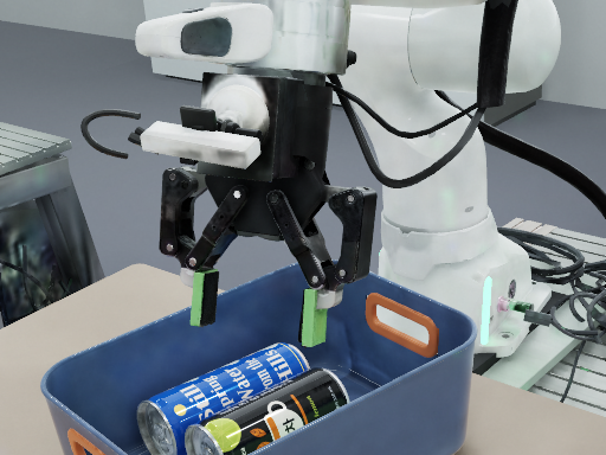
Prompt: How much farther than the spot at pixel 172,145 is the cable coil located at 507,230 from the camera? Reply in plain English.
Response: The camera's distance to the cable coil located at 507,230 is greater than its distance to the spot at pixel 172,145 by 767 mm.

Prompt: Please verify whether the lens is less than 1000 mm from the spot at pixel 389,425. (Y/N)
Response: Y

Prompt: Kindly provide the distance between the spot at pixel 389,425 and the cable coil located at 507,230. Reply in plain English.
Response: A string stretched from the spot at pixel 389,425 to the cable coil located at 507,230 would measure 668 mm.

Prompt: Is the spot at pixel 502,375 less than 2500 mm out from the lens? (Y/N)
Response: Y

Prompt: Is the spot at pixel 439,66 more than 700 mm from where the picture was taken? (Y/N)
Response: Y

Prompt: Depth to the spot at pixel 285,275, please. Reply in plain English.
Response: From the lens, the spot at pixel 285,275 is about 932 mm away.

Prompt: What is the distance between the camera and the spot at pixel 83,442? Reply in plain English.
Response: The distance from the camera to the spot at pixel 83,442 comes out to 745 mm.

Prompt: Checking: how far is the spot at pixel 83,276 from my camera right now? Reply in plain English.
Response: The estimated depth of the spot at pixel 83,276 from the camera is 2183 mm.

